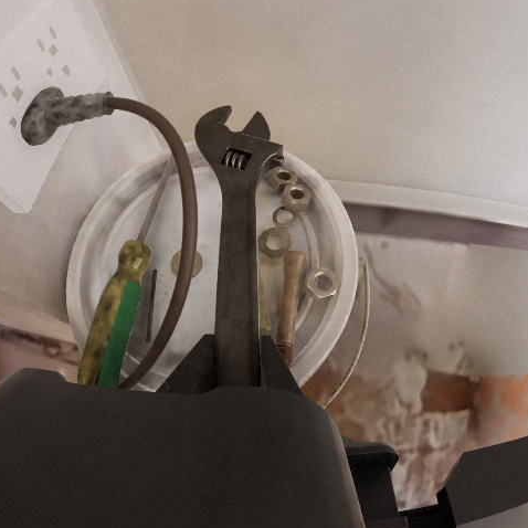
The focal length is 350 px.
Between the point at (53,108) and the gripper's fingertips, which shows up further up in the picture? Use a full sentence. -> The point at (53,108) is further up in the picture.
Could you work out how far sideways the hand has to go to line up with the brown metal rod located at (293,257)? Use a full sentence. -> Measured left/right from the fingertips, the brown metal rod located at (293,257) sits 2.7 cm to the right.
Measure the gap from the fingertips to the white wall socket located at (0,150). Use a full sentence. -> The white wall socket located at (0,150) sits 14.5 cm from the gripper's fingertips.
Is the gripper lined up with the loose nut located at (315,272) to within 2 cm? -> No.
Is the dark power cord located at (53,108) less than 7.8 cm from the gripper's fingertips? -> No.
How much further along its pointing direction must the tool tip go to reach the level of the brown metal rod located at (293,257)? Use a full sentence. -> For the fingertips to be even with the brown metal rod located at (293,257), the arm must advance 4.9 cm.
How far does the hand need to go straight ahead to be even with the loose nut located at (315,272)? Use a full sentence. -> The axial distance from the jaws to the loose nut located at (315,272) is 4.5 cm.
